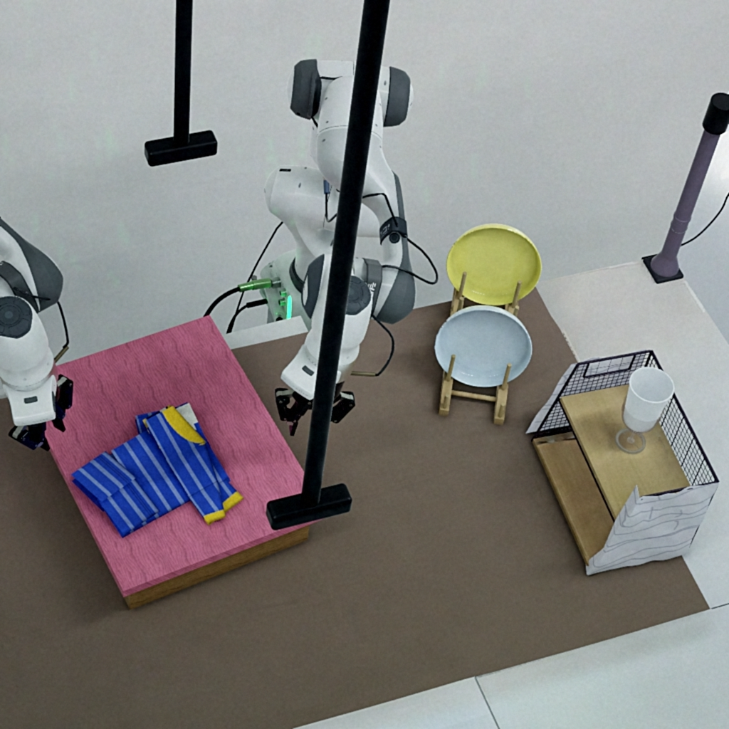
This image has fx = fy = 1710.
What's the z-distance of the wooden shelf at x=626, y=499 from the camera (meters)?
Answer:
3.01 m.
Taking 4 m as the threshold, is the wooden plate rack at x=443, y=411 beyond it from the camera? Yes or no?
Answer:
No.
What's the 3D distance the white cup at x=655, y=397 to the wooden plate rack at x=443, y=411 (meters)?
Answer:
0.43 m.
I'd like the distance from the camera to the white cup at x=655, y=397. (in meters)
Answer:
3.02 m.
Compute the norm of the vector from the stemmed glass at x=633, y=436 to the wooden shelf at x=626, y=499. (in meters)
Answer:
0.13 m.
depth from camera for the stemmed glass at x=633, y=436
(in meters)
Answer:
3.07 m.
